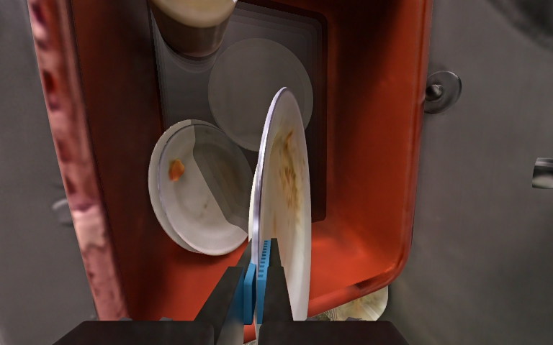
Work out whether the white plate at <158, 213> or the point at <215, 220> is the more distant one.

The point at <215, 220>

What is the distance between the point at <348, 183> and the white plate at <158, 213>, measured point to point? Round it. Write numbers in words.

Fourteen inches

Say the depth of the point at <196, 202>. Round it. Write numbers in words.

Fourteen inches

Range to the point at <68, 149>? Round it. Write numbers in words.

Six inches

Which is farther away in this picture, the point at <184, 259> or the point at <348, 183>?

The point at <348, 183>

the depth at the point at <371, 208>? Round it. Write numbers in words.

Sixteen inches

